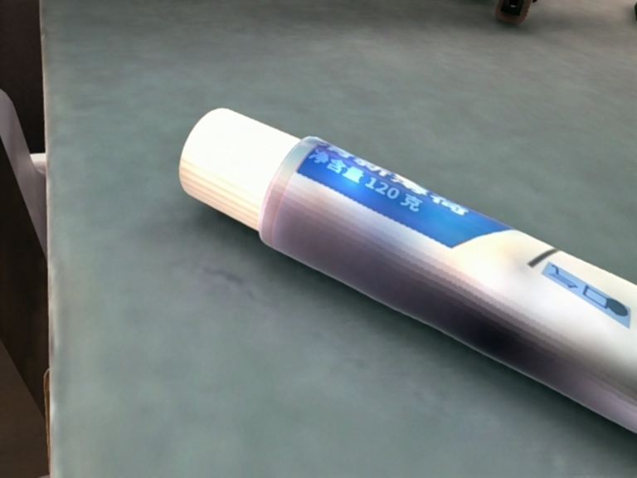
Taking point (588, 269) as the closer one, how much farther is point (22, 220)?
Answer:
about 246 mm
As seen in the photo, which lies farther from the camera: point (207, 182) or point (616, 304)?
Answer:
point (207, 182)
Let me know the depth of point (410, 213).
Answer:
about 118 mm
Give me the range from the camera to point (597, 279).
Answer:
about 116 mm
